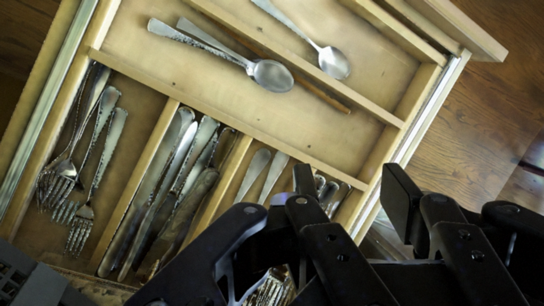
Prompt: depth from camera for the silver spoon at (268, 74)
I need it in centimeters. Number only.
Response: 40.7

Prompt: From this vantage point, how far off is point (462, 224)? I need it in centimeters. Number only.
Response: 9.8

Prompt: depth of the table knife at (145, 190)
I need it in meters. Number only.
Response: 0.410

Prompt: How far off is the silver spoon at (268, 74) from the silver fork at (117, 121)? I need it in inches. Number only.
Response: 7.1

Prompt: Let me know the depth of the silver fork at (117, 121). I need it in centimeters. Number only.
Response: 38.8

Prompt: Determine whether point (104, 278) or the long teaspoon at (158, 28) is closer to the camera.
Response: long teaspoon at (158, 28)

